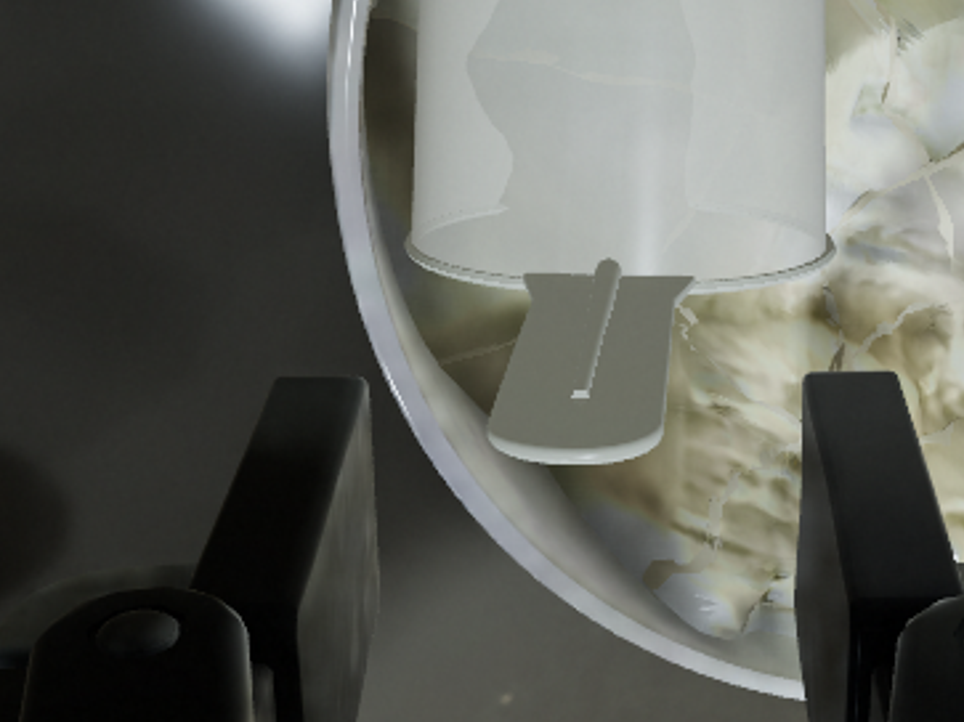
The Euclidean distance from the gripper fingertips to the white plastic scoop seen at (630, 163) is 5 cm.
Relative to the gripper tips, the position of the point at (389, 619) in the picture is lower.
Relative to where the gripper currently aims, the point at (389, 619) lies 3 cm to the left and 9 cm down.
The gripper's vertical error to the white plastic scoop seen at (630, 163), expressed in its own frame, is 1 cm up.
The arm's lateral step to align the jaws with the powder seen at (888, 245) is 4 cm to the right.
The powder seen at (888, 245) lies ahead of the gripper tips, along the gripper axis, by 11 cm.
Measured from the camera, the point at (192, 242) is 28 cm away.
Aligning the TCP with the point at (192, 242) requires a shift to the left.
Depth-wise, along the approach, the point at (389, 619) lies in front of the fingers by 13 cm.
